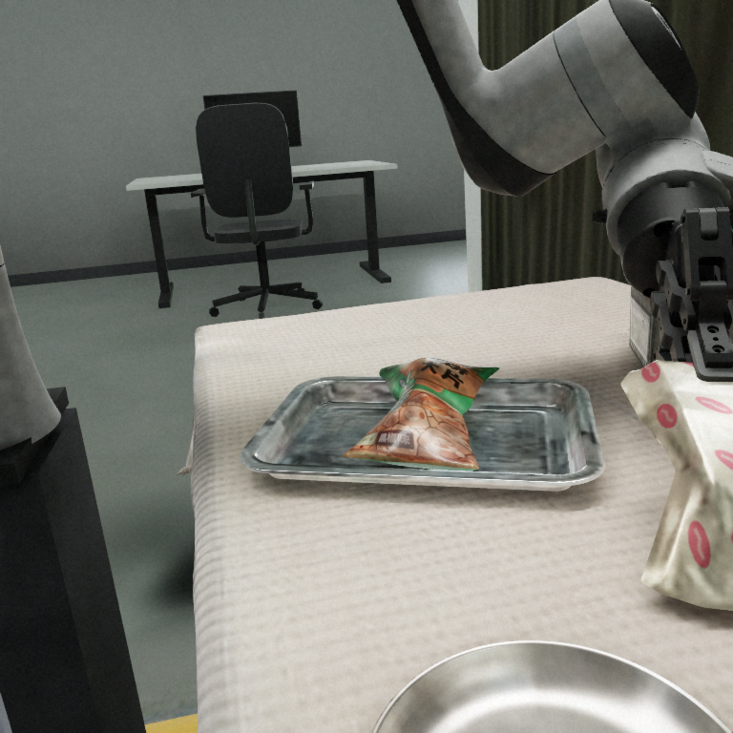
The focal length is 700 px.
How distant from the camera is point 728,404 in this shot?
1.249 feet

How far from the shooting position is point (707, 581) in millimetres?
336

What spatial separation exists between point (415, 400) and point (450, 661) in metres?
0.24

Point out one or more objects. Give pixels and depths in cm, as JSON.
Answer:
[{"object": "snack bag", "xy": [415, 428], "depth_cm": 49.6}]

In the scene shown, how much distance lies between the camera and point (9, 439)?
0.55 m

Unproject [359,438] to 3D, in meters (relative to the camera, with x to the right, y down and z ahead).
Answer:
(-0.006, 0.057, 0.556)

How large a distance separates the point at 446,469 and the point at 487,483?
0.03 m

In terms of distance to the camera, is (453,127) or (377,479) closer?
(377,479)

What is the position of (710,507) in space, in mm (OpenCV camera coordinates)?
(170, 70, 346)

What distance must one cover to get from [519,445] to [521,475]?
82 millimetres

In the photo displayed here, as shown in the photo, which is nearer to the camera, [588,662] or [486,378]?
[588,662]

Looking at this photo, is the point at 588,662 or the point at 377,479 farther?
the point at 377,479

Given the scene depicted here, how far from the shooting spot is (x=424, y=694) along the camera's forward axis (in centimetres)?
29.2

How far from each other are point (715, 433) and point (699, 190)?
205mm

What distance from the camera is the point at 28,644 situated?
1.936ft

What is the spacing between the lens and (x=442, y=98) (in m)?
0.56

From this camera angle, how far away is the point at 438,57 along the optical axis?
1.794 ft

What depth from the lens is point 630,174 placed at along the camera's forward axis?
519 mm
